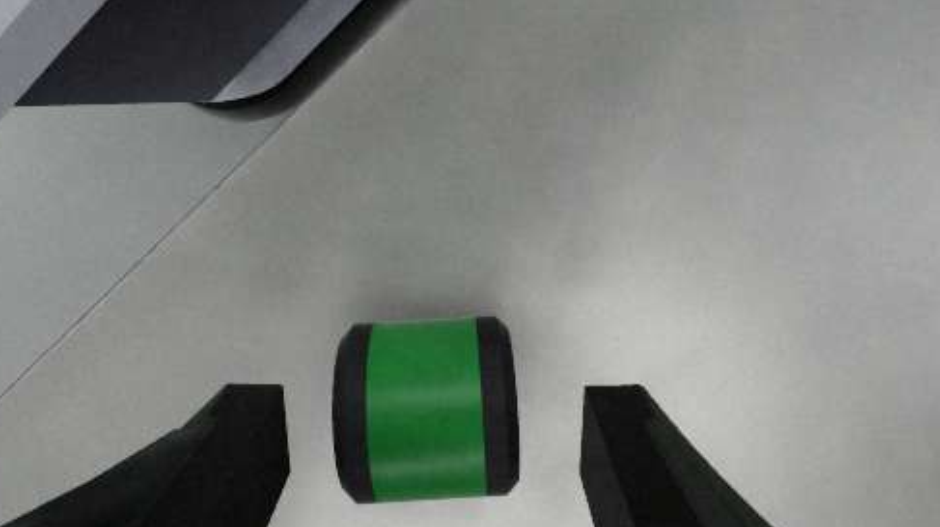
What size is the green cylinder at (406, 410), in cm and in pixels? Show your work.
Real size ≈ 3.6 cm
Opposite edges: (332, 415), (517, 404)
Size in the image = √((517 − 332)² + (415 − 404)²) = 185 px
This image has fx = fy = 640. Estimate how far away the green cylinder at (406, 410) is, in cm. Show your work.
Distance = focal length × real size / size in the image = 640 × 3.6 / 185 = 12.5 cm
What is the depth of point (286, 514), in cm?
16.9
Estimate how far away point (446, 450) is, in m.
0.121
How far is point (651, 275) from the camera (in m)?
0.153
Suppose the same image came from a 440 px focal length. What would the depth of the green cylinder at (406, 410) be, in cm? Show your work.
Distance = focal length × real size / size in the image = 440 × 3.6 / 185 = 8.6 cm
